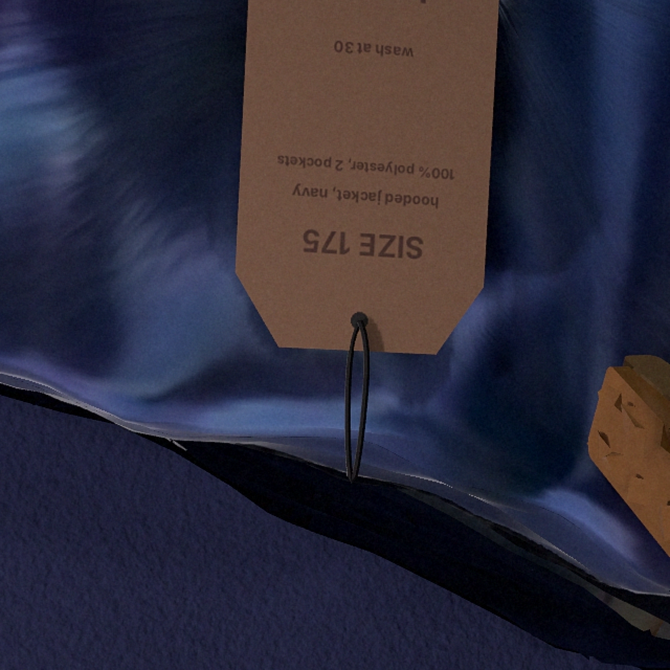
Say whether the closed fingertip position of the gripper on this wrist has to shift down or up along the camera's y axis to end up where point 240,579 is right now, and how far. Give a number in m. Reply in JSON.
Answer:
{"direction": "down", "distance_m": 0.074}

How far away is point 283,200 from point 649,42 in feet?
0.371

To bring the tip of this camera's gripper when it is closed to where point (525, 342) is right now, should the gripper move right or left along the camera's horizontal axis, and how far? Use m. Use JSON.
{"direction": "right", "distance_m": 0.060}

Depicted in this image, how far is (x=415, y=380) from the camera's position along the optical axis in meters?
0.164

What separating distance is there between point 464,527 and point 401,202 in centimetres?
26.2

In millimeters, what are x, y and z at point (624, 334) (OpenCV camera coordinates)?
(88, 0, 177)

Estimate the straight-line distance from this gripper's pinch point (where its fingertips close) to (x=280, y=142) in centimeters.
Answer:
9.0

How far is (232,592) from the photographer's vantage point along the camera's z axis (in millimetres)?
198

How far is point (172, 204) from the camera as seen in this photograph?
0.472 ft

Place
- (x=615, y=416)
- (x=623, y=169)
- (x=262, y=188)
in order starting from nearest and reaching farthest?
(x=615, y=416) < (x=262, y=188) < (x=623, y=169)

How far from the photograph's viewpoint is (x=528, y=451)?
173 mm

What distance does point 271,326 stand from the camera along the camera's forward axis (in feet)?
0.450

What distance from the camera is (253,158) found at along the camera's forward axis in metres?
0.136

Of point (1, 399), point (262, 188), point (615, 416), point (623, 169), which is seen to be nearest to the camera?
point (615, 416)

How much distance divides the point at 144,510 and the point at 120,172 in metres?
0.112

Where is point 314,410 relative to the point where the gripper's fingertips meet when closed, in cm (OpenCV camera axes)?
(0.0, 1.2, 9.8)

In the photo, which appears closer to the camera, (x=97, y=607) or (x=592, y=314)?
(x=592, y=314)

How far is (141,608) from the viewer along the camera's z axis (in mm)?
194

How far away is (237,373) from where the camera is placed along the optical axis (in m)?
0.152

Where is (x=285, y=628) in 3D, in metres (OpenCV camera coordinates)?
(-0.017, 0.101, 0.201)

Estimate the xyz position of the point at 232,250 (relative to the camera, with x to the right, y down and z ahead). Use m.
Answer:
(-0.026, -0.022, 0.149)

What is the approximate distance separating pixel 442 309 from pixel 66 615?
15.9 cm

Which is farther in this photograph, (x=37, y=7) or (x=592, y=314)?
(x=592, y=314)

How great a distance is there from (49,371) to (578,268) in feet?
0.477

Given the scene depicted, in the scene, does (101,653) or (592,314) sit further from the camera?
(101,653)

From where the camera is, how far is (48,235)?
142 millimetres

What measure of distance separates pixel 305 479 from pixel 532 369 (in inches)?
4.88
